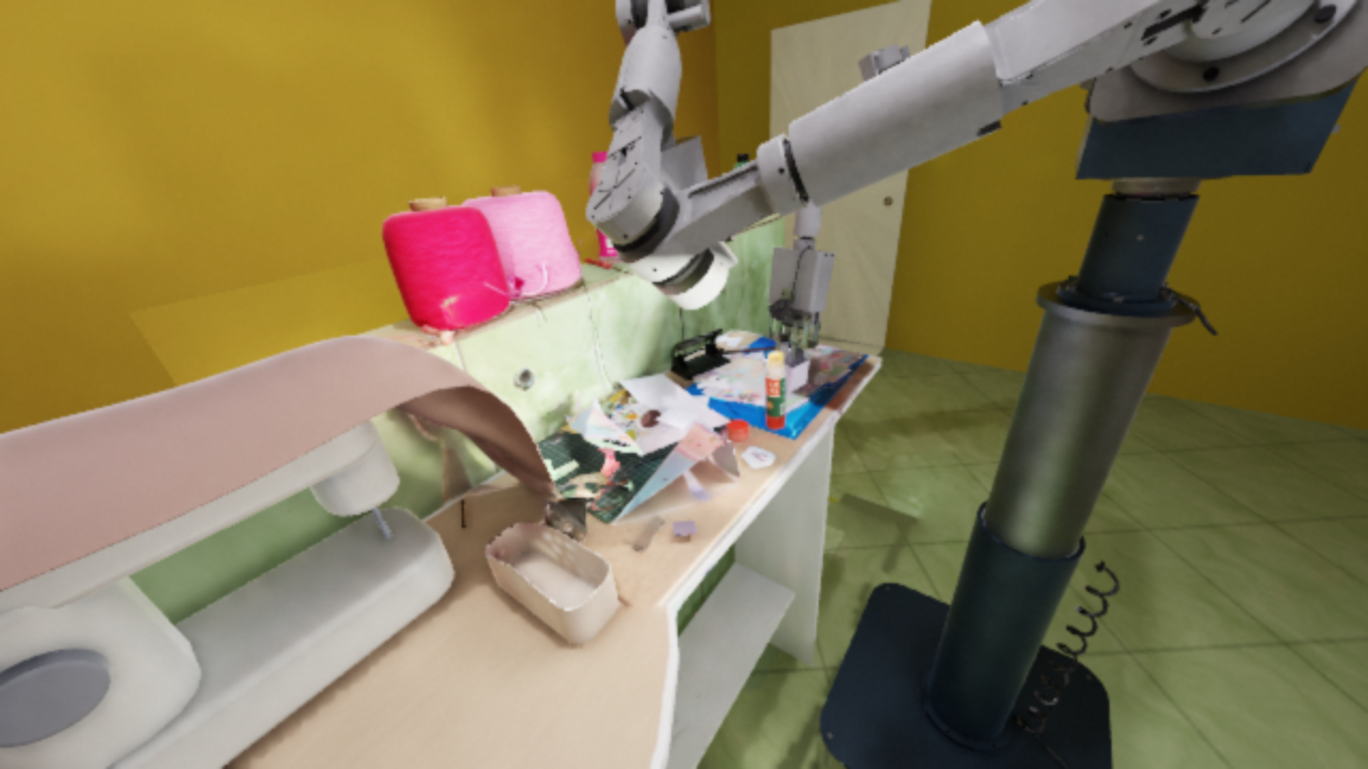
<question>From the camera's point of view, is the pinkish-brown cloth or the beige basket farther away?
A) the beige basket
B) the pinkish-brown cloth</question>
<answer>A)</answer>
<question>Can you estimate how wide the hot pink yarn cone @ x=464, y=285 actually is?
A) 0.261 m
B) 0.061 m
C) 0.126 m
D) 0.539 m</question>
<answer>C)</answer>
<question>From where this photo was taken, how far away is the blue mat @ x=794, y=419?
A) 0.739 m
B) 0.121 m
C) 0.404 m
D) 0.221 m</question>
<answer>A)</answer>
